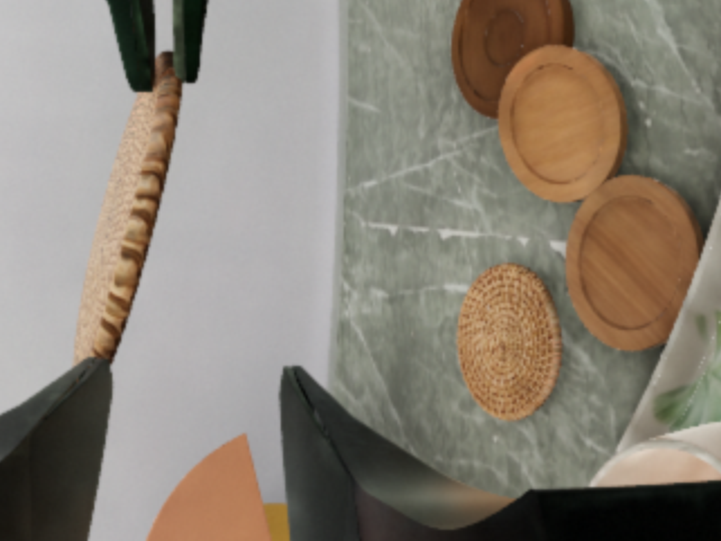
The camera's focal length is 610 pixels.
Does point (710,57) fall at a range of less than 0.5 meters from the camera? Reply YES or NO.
YES
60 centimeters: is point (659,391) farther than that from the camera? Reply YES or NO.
NO
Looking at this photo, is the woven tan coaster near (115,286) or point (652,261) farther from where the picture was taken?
point (652,261)
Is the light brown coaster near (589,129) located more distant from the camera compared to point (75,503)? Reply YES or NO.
YES
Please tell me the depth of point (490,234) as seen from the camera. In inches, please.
16.5 inches
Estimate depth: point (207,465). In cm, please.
30.5 centimeters
